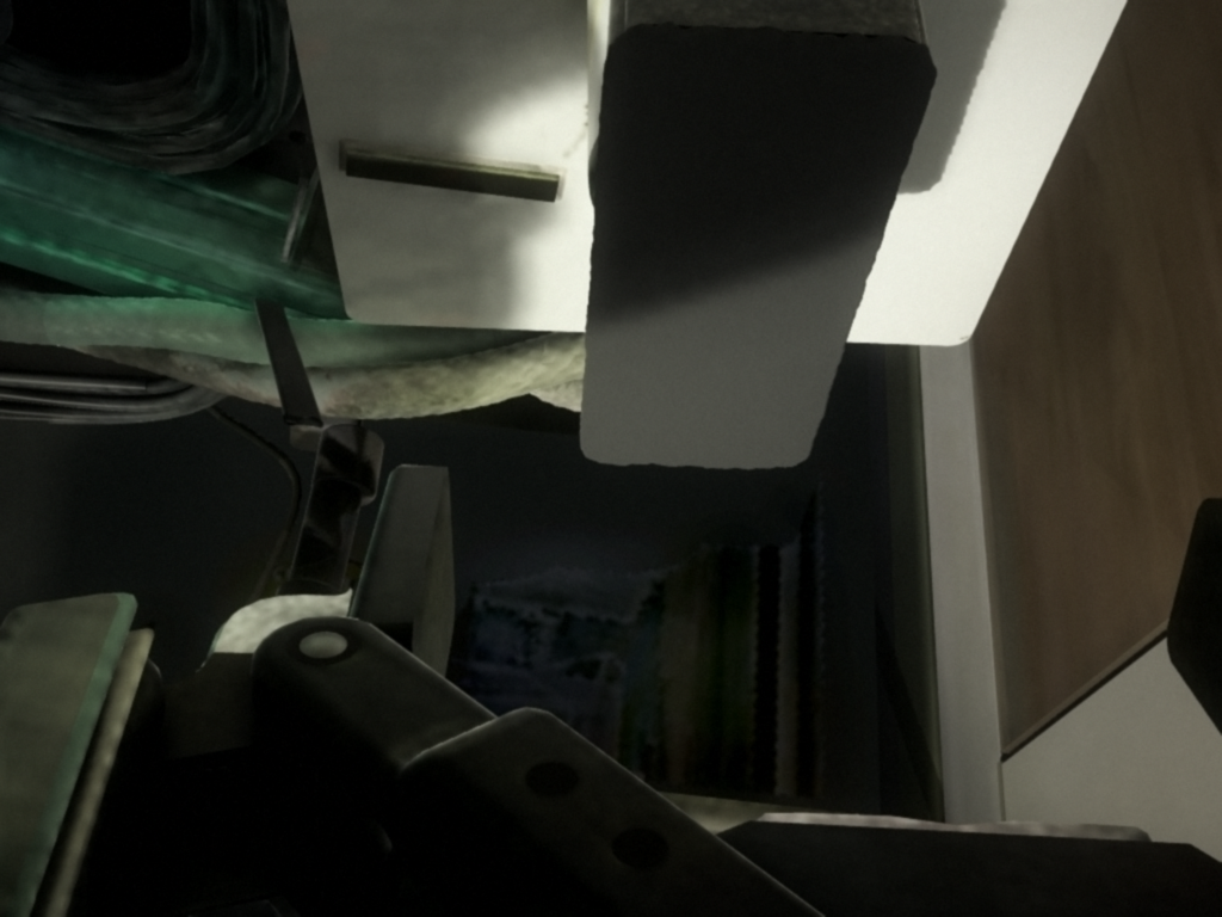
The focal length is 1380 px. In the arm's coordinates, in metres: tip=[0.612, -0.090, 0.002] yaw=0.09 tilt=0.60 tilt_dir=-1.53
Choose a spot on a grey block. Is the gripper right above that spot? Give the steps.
Grey block: at (736, 122)
Spot straight below the gripper: (796, 69)
Error right in the image: about -0.008 m
Error up in the image: about -0.011 m
Image right, in the arm's axes = (cos(yaw), sin(yaw)) = (cos(0.09), sin(0.09)) = (0.996, 0.090)
Image up, in the arm's axes = (-sin(yaw), cos(yaw)) = (-0.090, 0.996)
Move = error right * image right + error up * image up = -0.008 * (0.996, 0.090) + (-0.011) * (-0.090, 0.996) = (-0.007, -0.012) m
Goal = tip + move = (0.612, -0.090) + (-0.007, -0.012) = (0.605, -0.102) m
Distance to move = sqrt((-0.007)^2 + (-0.012)^2) = 0.014 m
Lined up (within 0.02 m)? 0.014 < 0.02, so yes
